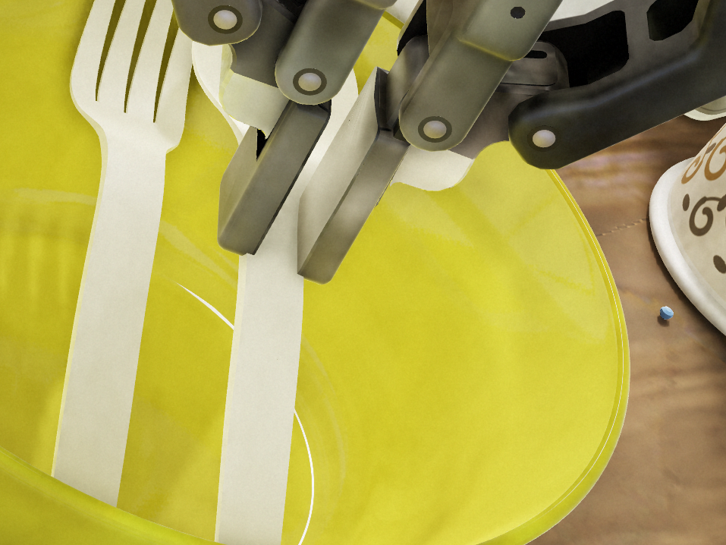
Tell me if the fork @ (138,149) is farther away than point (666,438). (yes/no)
no
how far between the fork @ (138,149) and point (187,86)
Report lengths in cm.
3.6 cm
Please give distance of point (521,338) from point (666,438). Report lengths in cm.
9.4 cm
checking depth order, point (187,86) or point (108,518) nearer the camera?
point (108,518)
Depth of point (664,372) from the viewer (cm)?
56.5 cm
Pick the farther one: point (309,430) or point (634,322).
point (634,322)
